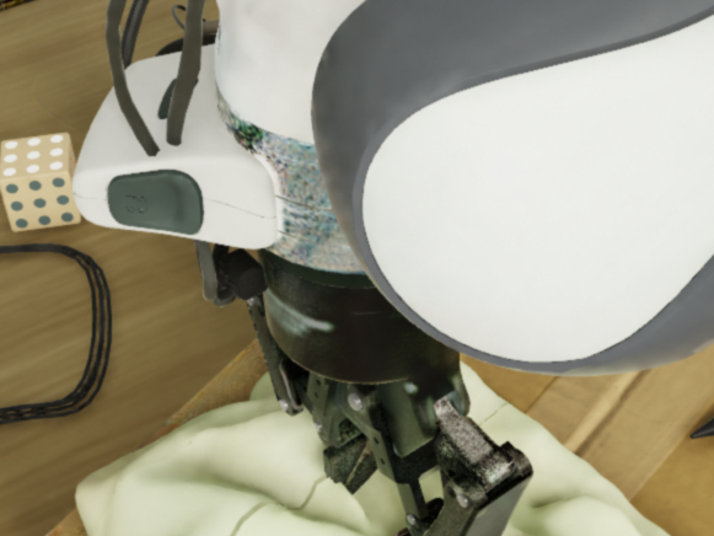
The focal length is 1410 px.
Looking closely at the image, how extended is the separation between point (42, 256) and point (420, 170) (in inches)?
36.46

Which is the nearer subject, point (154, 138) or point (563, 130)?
point (563, 130)

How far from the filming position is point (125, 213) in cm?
43.0

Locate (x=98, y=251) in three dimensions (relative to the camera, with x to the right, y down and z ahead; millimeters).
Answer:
(-210, -13, 1153)

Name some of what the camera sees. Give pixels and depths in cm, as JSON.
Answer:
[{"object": "black cable", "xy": [64, 250], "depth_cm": 115.1}]

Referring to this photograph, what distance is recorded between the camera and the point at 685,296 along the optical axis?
10.50 inches

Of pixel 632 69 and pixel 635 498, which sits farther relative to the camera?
pixel 635 498

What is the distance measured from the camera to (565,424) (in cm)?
64.2

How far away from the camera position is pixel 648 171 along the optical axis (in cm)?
25.1

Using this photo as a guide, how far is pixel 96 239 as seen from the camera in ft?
3.82

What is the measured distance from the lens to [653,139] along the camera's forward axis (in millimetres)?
248

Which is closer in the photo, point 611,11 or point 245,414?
point 611,11

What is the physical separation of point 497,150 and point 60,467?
2.545 ft

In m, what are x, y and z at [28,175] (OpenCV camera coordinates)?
(-0.264, -0.075, 1.144)

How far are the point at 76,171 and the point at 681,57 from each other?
0.23 m

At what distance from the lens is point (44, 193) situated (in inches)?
45.47

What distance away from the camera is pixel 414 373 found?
0.46m

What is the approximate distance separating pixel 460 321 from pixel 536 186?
0.04 m
